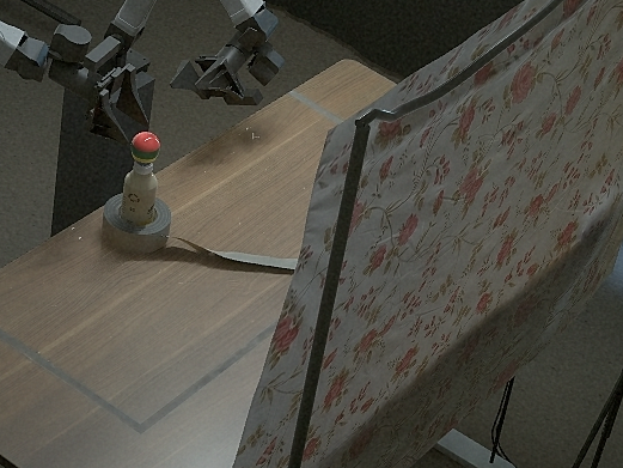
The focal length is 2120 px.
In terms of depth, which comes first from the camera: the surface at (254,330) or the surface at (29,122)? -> Comparing how far the surface at (254,330) and the surface at (29,122) are from the camera, the nearer is the surface at (254,330).
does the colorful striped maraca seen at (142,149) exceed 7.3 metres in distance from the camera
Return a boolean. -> False
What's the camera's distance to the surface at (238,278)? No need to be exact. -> Along the camera's viewing axis, the surface at (238,278) is 4.2 metres out.
